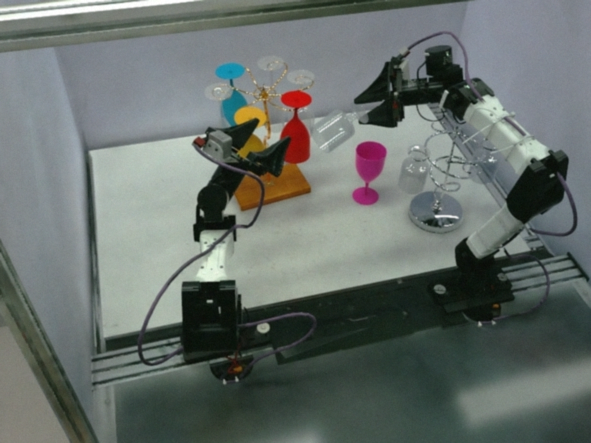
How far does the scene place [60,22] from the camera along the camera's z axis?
1.735 ft

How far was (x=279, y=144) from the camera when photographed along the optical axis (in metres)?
1.217

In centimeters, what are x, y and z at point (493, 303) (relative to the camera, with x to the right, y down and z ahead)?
(47.9, 19.8, 147.6)

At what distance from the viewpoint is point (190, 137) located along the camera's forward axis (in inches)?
75.95

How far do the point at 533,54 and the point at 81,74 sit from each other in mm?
1222

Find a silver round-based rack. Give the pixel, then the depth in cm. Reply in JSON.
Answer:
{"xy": [440, 208], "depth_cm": 167.1}

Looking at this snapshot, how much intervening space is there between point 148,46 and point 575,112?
3.699 ft

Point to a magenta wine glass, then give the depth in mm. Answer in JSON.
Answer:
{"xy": [369, 166], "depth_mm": 1616}

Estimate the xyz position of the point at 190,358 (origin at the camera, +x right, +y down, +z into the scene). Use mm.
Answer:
(-231, 301, 1345)

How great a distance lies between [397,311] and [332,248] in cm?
25.3

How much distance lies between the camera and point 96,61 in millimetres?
1678

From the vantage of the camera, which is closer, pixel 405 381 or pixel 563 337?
pixel 405 381

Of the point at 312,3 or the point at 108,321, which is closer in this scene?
the point at 312,3

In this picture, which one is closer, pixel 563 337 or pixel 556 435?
pixel 556 435

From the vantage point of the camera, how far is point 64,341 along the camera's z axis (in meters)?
1.131

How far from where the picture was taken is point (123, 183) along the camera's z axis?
1774 mm

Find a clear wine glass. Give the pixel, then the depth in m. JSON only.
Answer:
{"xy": [300, 76], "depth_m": 1.553}

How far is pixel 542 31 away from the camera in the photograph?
5.086ft

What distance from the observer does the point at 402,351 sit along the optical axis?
1.385 meters

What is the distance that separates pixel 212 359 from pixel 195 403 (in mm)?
112
